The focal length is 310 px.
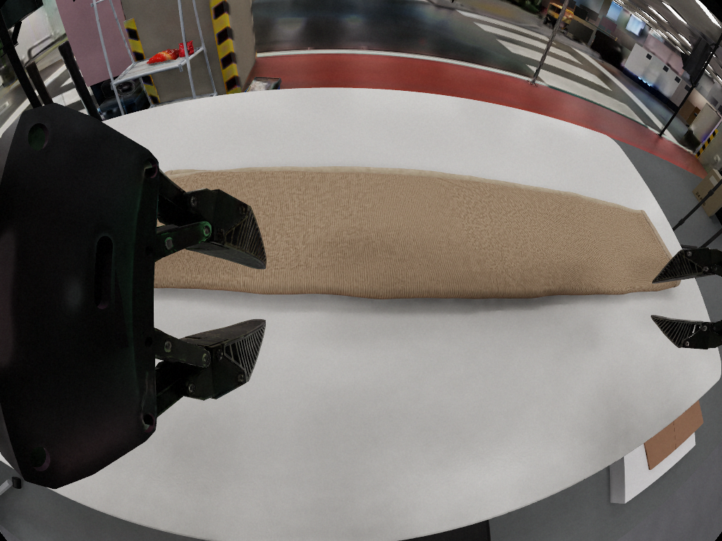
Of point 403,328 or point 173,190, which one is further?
point 403,328

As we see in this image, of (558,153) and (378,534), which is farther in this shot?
(558,153)

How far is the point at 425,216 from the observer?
31.9cm

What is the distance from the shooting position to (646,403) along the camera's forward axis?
23.7 cm

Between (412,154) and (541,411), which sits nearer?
(541,411)

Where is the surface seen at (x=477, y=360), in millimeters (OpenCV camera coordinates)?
(107, 82, 259)

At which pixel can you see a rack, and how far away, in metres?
(178, 64), 1.206 metres

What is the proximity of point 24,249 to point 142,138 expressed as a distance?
49.9cm

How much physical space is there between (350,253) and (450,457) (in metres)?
0.20

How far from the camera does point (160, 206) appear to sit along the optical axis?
93 mm

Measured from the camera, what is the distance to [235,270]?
0.851 feet

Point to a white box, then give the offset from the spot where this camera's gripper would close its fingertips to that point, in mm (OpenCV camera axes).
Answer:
[633,479], offset (1210, 859, 500)

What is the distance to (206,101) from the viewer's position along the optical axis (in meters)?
0.43

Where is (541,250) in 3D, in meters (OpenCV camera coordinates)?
(0.207, -0.023, 0.312)

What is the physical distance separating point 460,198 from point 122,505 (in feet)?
1.58

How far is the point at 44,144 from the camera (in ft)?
0.11

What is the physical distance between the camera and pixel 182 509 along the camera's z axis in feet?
0.56

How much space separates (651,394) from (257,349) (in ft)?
1.48

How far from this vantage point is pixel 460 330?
272 millimetres
